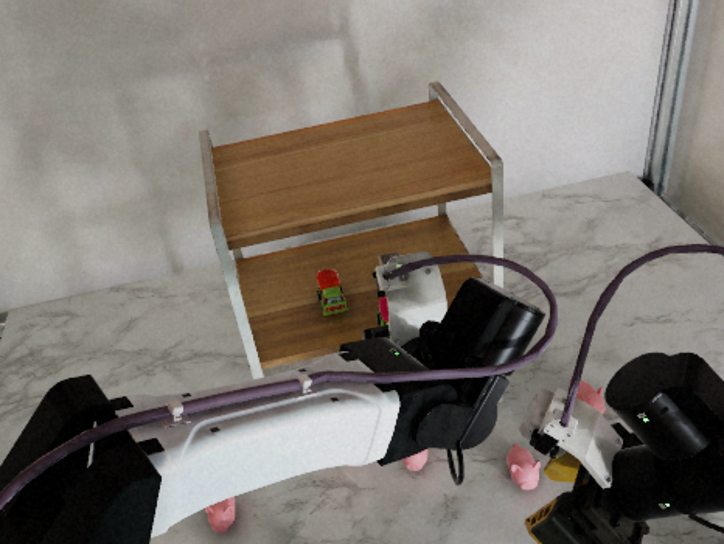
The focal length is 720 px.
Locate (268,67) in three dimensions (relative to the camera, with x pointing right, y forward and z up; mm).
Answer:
(-138, 1025, 299)

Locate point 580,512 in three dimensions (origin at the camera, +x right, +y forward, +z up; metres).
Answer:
(0.177, 0.620, -0.195)

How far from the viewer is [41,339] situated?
43.60 inches

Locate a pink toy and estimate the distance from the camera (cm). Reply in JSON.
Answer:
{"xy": [527, 476], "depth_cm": 83.4}

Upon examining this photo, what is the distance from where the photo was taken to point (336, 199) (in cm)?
73.3

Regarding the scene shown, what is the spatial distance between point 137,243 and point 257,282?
339 mm

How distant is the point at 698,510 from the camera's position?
0.579 meters

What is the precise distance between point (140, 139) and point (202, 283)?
265mm

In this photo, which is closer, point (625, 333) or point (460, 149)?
point (460, 149)

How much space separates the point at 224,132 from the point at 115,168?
175 mm

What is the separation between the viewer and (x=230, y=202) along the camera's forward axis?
2.455ft

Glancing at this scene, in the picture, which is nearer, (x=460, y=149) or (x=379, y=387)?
(x=379, y=387)

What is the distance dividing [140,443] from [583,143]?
3.469 ft

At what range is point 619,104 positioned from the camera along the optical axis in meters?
1.218

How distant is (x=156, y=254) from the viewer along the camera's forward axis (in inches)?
46.27

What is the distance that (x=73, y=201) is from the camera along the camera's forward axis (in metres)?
1.079

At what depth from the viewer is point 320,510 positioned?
0.844 meters

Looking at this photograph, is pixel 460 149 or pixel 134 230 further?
pixel 134 230
